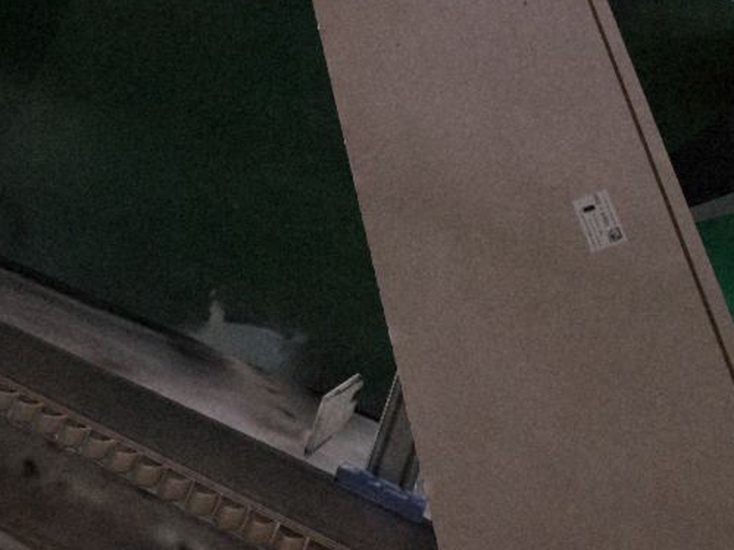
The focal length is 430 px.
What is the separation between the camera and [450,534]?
0.489 meters

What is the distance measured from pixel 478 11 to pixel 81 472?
0.961 meters

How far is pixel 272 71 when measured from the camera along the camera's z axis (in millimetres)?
1631

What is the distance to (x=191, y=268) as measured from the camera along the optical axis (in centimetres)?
173.1

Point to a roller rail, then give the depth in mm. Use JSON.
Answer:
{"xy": [178, 444], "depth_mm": 664}

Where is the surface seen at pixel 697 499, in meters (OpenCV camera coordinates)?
(0.324, 0.209, 0.411)

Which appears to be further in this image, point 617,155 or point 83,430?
point 83,430

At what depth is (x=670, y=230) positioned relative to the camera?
15.99 inches

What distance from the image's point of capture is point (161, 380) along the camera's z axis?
3.938ft

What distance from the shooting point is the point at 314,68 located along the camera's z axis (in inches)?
62.08

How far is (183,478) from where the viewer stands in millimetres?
623

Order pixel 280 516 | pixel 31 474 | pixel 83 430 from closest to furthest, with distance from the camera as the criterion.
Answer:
pixel 280 516 → pixel 83 430 → pixel 31 474

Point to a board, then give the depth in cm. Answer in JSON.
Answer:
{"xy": [640, 499], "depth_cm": 42.8}

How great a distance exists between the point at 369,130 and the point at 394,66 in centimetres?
8.6

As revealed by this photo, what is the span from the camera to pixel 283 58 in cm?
161.7

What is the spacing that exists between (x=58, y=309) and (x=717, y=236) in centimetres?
193.8

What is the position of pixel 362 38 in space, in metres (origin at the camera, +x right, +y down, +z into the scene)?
(0.000, -0.305, 0.514)

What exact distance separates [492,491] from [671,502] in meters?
0.172

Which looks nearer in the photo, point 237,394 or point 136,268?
point 237,394
